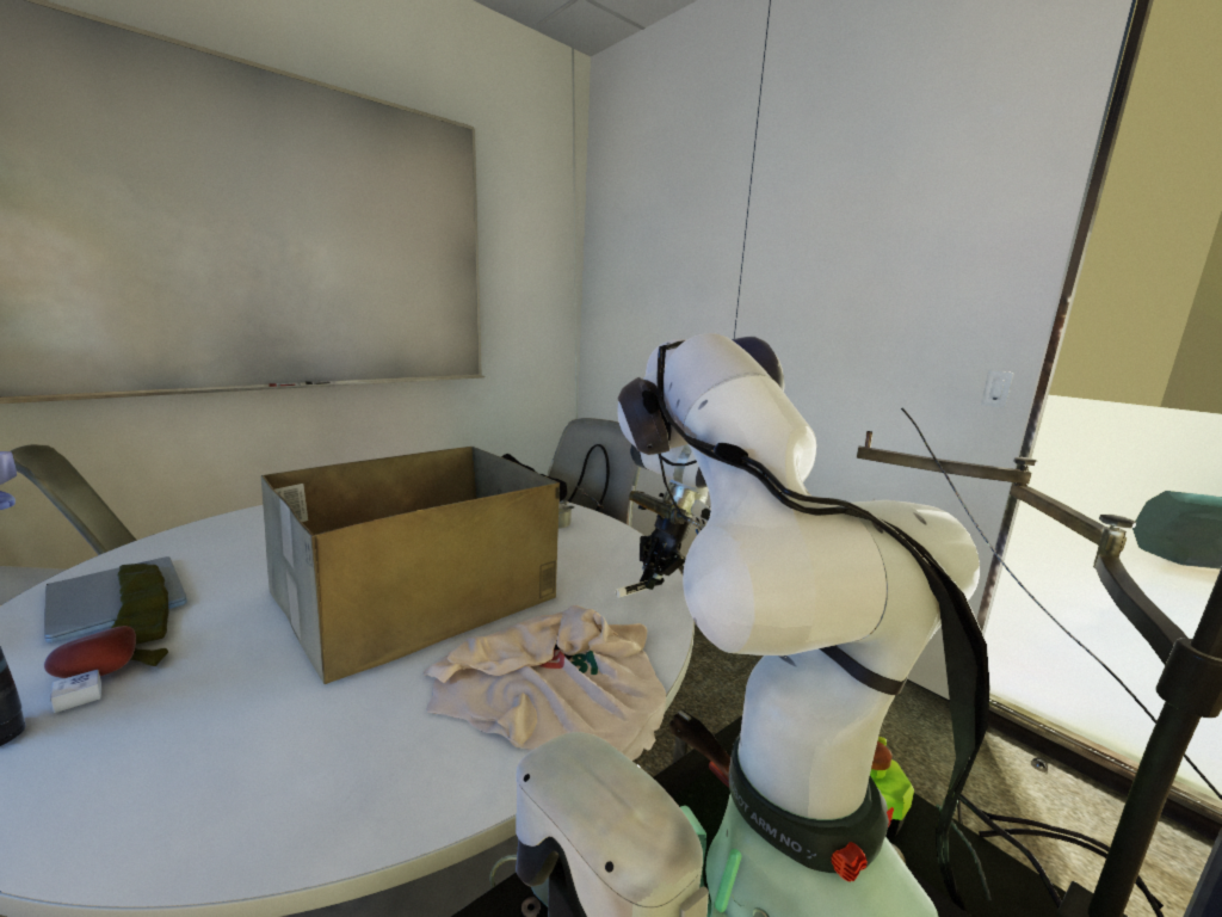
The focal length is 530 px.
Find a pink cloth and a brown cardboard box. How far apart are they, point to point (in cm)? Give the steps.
Pink cloth: pixel (618, 682), depth ≈ 88.6 cm
Brown cardboard box: pixel (369, 584), depth ≈ 87.2 cm
Difference across the image ≈ 43.9 cm
Depth difference = 88.6 - 87.2 = 1.4 cm
Distance = √(difference across the image² + depth difference²) = √(43.9² + 1.4²) = 43.9 cm
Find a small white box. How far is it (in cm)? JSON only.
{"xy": [61, 697], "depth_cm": 77.4}
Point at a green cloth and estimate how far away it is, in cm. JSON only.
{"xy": [148, 605], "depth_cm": 100.1}
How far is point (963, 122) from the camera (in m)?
1.736
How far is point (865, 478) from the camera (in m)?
2.126
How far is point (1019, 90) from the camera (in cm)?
161.9
